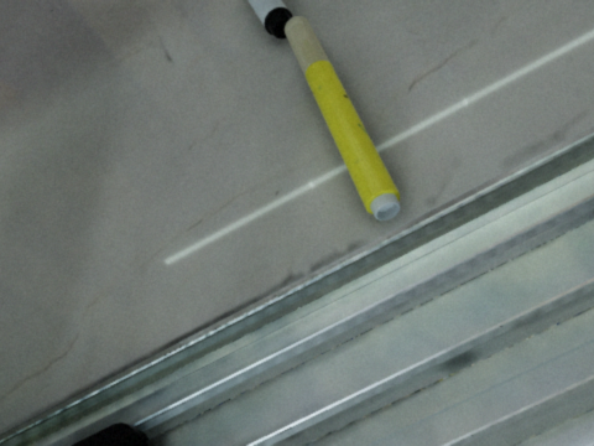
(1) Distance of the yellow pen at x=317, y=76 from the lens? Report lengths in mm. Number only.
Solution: 306
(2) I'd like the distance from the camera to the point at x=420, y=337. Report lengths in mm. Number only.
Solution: 232
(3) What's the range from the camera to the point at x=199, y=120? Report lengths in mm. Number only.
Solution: 346
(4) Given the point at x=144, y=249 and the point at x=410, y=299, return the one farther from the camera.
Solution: point at x=144, y=249
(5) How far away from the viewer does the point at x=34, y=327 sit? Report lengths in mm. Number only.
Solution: 316
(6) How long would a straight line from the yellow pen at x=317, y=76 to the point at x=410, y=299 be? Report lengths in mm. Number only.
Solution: 124
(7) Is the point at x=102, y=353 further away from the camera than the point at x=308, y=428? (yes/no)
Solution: yes
